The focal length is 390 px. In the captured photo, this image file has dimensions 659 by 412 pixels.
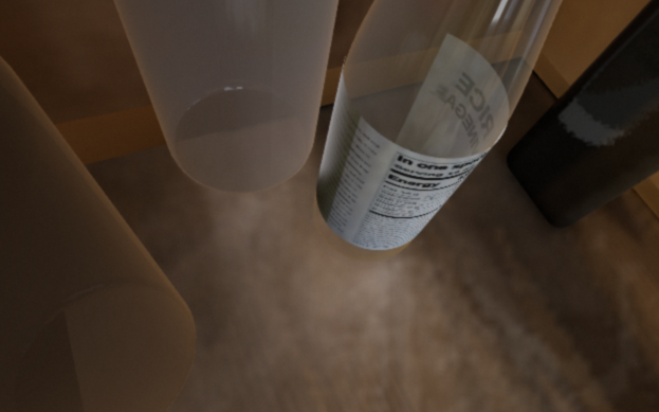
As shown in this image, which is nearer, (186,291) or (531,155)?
(186,291)

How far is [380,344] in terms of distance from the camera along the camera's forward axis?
0.580 feet

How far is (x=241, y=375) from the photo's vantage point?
16.8cm

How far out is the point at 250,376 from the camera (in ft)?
0.552

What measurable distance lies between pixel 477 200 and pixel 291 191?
0.336 feet

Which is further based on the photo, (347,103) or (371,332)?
(371,332)

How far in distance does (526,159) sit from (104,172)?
0.210 m

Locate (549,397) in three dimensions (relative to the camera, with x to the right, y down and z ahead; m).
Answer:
(0.102, 0.087, 0.174)

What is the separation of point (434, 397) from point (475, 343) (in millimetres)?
30

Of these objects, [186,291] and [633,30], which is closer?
[633,30]

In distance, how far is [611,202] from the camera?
0.222 metres

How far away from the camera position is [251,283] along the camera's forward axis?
0.182 m

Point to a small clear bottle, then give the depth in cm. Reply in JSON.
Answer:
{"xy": [446, 76], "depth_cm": 8.2}

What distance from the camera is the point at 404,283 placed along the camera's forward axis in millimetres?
189

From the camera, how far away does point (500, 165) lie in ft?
0.738

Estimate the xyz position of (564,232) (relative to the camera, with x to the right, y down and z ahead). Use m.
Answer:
(0.139, 0.016, 0.210)

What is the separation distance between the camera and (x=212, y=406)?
16.4 cm

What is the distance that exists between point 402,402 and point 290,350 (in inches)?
1.98
